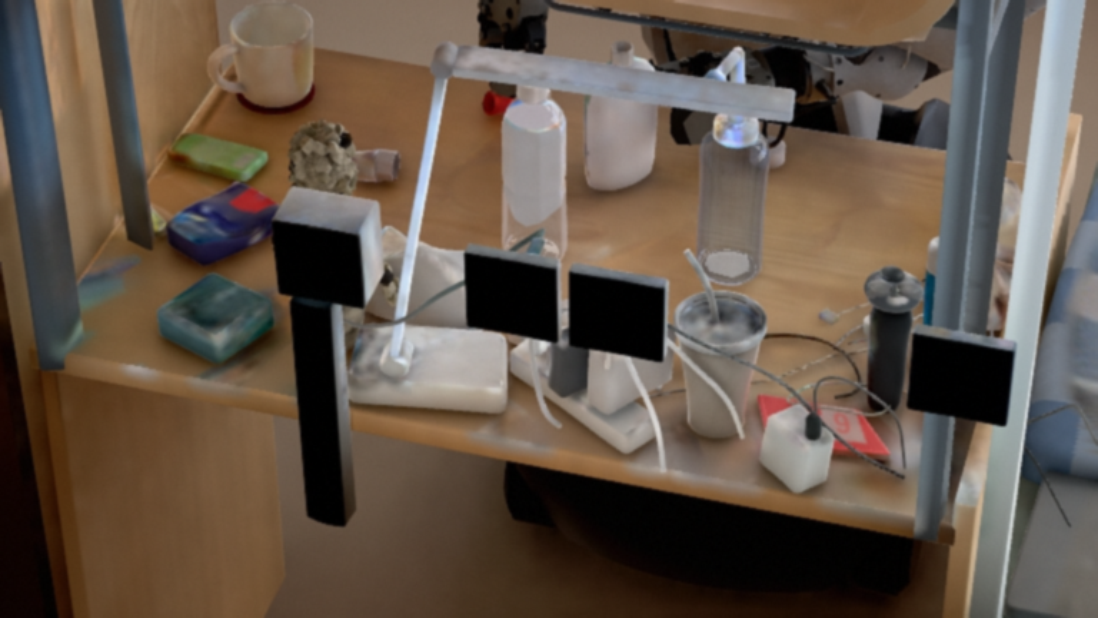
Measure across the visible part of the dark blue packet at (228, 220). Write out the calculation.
Real span ≈ 10.9 cm
Edge pixels: (174, 248), (271, 200)
Span in the image = sqrt((271 - 174)^2 + (248 - 200)^2) = 108 px
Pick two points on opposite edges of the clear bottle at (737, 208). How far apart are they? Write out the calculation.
Real span ≈ 6.5 cm
Edge pixels: (697, 206), (764, 210)
Span in the image = sqrt((764 - 697)^2 + (210 - 206)^2) = 67 px
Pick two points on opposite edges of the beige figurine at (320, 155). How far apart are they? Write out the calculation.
Real span ≈ 6.0 cm
Edge pixels: (288, 150), (352, 160)
Span in the image = sqrt((352 - 288)^2 + (160 - 150)^2) = 65 px
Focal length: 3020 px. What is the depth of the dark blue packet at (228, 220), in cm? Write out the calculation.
Depth = focal length * real span / span in the image = 3020 * 10.9 / 108 = 304.8 cm
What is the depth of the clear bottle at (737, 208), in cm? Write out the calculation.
Depth = focal length * real span / span in the image = 3020 * 6.5 / 67 = 293.0 cm
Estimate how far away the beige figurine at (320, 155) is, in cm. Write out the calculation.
Depth = focal length * real span / span in the image = 3020 * 6.0 / 65 = 278.8 cm
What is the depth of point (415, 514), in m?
3.806
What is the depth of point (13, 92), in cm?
266.4
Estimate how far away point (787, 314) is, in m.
2.909
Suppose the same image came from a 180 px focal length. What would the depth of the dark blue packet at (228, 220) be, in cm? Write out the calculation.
Depth = focal length * real span / span in the image = 180 * 10.9 / 108 = 18.2 cm
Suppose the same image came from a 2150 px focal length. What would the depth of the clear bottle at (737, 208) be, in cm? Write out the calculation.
Depth = focal length * real span / span in the image = 2150 * 6.5 / 67 = 208.6 cm
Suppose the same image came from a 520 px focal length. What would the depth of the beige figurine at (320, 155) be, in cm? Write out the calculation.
Depth = focal length * real span / span in the image = 520 * 6.0 / 65 = 48.0 cm
